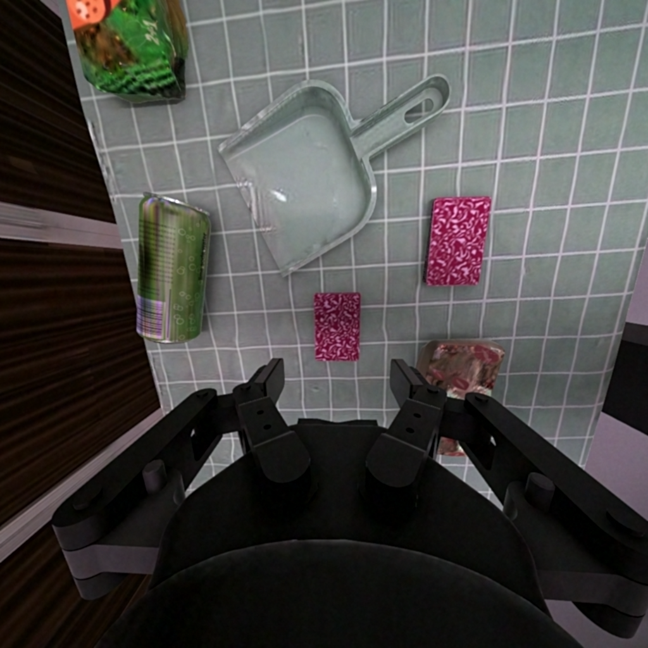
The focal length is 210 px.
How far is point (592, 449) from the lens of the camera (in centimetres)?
107.5

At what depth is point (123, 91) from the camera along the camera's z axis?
20.0 centimetres

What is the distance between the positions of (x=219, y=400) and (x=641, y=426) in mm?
625

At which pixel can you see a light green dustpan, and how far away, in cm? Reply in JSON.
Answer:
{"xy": [307, 181], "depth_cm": 23.2}

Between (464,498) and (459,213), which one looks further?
(459,213)

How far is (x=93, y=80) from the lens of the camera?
194 millimetres

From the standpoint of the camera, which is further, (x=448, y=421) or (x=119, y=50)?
(x=119, y=50)

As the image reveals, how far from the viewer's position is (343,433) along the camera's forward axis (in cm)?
7.6

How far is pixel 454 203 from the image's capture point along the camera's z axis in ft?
0.723

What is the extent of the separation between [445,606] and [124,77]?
36.0 cm

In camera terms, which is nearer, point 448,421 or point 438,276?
point 448,421

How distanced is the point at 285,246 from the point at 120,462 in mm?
226

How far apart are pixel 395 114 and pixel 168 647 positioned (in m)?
0.291

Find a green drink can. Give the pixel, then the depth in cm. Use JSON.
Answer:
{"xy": [174, 228], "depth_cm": 20.1}

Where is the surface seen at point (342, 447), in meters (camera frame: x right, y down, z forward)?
(0.006, 0.040, 0.070)

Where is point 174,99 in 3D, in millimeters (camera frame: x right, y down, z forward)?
(-153, -230, 219)

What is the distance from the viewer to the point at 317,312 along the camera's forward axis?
265mm

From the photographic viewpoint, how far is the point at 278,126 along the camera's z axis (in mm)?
220

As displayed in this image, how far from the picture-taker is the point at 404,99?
0.610 feet
